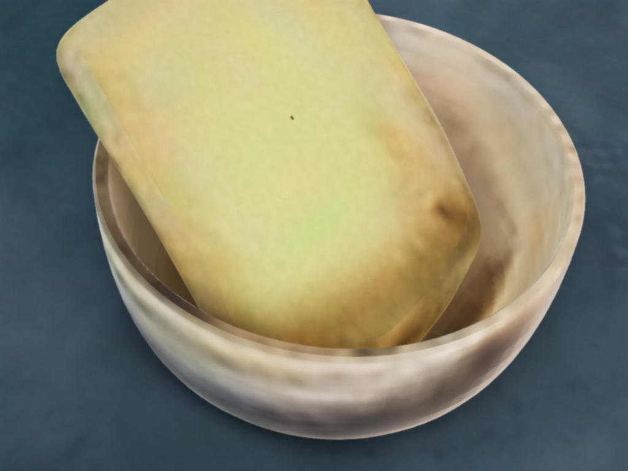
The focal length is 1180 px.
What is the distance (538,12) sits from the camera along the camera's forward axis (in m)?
0.408

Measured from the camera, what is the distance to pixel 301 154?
27.7cm

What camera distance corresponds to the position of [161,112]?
26.5 cm

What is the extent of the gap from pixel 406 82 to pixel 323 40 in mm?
24

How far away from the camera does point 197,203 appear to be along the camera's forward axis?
0.263 meters

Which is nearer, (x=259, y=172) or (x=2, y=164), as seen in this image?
(x=259, y=172)

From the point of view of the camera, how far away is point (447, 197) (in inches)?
11.42

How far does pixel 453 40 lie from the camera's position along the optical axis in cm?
31.3

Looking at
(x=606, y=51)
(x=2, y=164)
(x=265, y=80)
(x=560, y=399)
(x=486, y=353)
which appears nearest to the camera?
(x=486, y=353)

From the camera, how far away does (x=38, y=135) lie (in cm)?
35.6

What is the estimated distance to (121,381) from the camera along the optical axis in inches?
11.74

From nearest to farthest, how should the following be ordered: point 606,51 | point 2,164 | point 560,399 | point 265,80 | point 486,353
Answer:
point 486,353 < point 265,80 < point 560,399 < point 2,164 < point 606,51

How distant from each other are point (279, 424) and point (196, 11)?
0.321 feet

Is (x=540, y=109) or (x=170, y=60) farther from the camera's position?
(x=540, y=109)

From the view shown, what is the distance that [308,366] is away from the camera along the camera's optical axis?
245 millimetres

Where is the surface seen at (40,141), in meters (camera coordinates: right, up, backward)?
(-0.082, 0.028, -0.354)

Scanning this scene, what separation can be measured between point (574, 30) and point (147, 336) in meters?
0.203

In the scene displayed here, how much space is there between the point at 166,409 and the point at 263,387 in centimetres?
4.7

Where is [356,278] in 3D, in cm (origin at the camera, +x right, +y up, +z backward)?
(1.0, -1.0, -27.4)

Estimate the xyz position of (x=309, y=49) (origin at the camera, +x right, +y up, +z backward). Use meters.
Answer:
(-0.001, 0.045, -0.286)

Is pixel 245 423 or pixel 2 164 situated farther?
pixel 2 164

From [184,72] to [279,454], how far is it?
9.4 centimetres

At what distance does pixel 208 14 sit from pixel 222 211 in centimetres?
4.9
